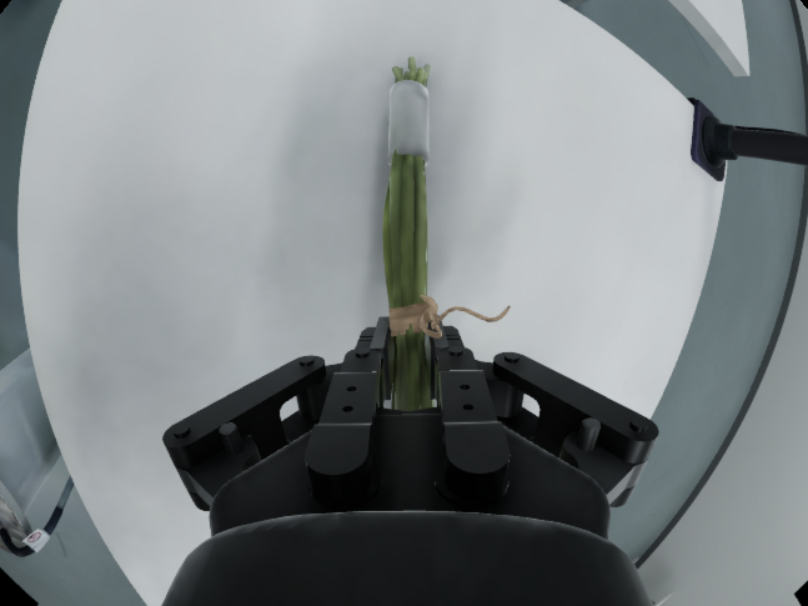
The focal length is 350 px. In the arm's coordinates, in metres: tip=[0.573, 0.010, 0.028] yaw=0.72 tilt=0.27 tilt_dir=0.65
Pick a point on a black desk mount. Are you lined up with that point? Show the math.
Black desk mount: pixel (714, 140)
Spot straight below the gripper: (385, 305)
Error right in the image ~ 0.313 m
Error up in the image ~ 0.140 m
Image right, in the arm's axes = (cos(yaw), sin(yaw)) = (cos(0.72), sin(0.72)) = (0.752, 0.659)
Image up, in the arm's axes = (-sin(yaw), cos(yaw)) = (-0.659, 0.752)
Move = error right * image right + error up * image up = 0.313 * (0.752, 0.659) + 0.140 * (-0.659, 0.752) = (0.143, 0.312) m
New position = tip + move = (0.573, 0.010) + (0.143, 0.312) = (0.716, 0.322) m
Distance to move = sqrt(0.143**2 + 0.312**2) = 0.343 m
Lined up (within 0.02 m)? 0.343 >= 0.02, so no
